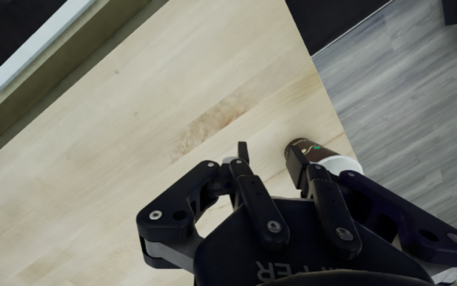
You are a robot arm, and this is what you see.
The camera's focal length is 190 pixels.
Query: fingertips to the spot at 106,61, forward component along the gripper's axis only, in millimeters?
Result: 137 millimeters
Query: How far does the arm still need to advance before the fingertips are even with the spot at 196,1, in millimeters?
Result: 158 millimeters
Query: Sideways adjustment for the spot at 196,1, in millimeters?
Result: left 88 millimeters
Query: Give me the in-plane correction for aiming the gripper at the spot at 102,104. Give it in millimeters.
Result: left 244 millimeters, up 14 millimeters
Query: What's the left-right and up-down distance between where the gripper is pointing and the spot at 106,61, in millimeters?
Result: left 224 millimeters, up 78 millimeters
